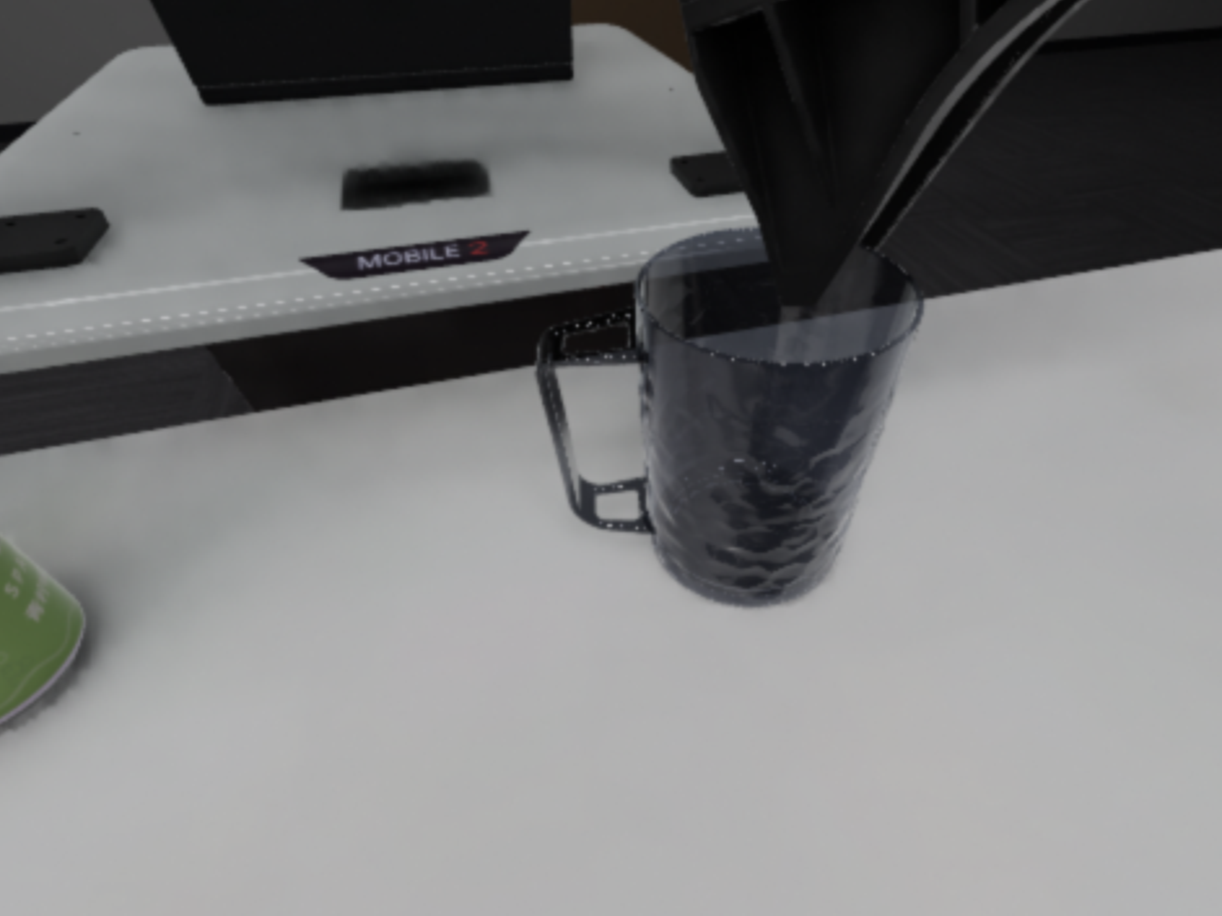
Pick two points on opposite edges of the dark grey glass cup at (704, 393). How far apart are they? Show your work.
Physical size ≈ 9.8 cm
Opposite edges: (542, 336), (873, 453)
Size in the image = √((873 − 542)² + (453 − 336)²) = 351 px
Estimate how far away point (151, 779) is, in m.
0.178
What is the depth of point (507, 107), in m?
0.638
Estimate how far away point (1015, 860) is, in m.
0.162
